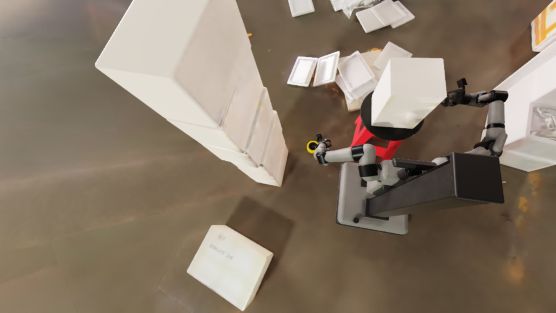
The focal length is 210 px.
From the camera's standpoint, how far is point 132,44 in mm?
501

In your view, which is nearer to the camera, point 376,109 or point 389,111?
point 389,111

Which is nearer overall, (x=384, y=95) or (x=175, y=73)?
(x=175, y=73)

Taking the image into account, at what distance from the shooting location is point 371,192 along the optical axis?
54.71 inches

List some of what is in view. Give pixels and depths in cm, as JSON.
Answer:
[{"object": "white styrofoam box", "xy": [398, 85], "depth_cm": 105.9}, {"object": "foam box tower", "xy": [251, 89], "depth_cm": 86.7}]

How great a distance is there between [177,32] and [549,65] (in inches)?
83.08

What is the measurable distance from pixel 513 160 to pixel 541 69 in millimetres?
616

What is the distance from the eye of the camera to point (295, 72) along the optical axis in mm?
2213

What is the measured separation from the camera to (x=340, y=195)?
1609 millimetres

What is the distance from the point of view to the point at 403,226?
1464 mm

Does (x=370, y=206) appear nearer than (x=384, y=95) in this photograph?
No

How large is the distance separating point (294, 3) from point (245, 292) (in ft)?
9.791

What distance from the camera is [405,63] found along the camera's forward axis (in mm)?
1091

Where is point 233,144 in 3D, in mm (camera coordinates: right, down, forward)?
(-170, -46, 809)

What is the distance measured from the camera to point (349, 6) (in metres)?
2.358

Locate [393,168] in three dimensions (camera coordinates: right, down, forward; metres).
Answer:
(0.583, 0.059, 1.079)

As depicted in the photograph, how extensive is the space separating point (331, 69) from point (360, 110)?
2.835 ft

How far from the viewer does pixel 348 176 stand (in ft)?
5.333
